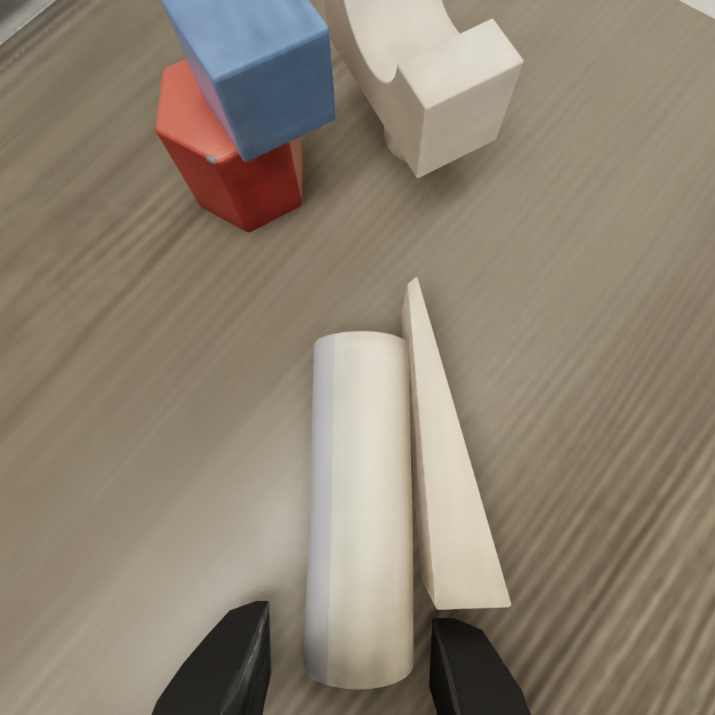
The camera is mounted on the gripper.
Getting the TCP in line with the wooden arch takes 23 millimetres right and 151 millimetres up.
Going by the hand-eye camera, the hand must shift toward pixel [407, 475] up.
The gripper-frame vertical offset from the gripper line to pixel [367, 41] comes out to 170 millimetres up.
